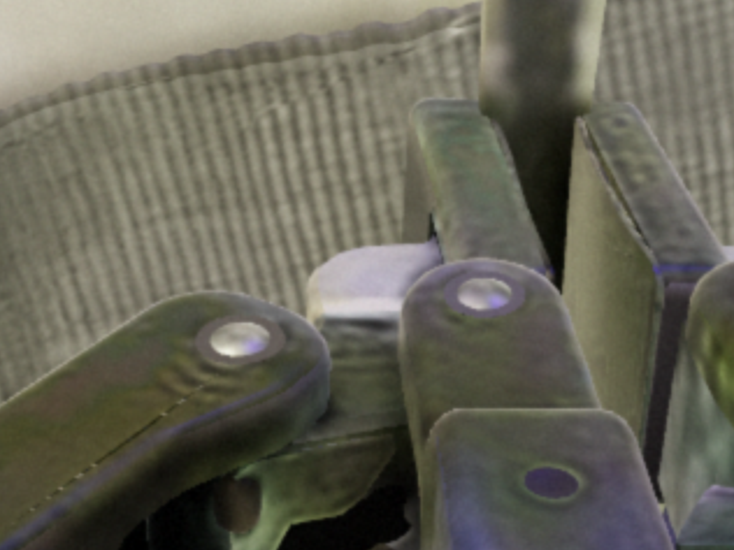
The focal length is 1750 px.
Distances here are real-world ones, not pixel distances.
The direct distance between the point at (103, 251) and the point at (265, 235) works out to three centimetres.
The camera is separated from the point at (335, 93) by twenty-seven centimetres.
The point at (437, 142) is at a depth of sixteen centimetres.
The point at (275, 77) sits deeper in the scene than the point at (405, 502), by fourteen centimetres.
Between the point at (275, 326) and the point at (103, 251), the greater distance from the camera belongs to the point at (103, 251).
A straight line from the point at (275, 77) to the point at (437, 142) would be twelve centimetres long.
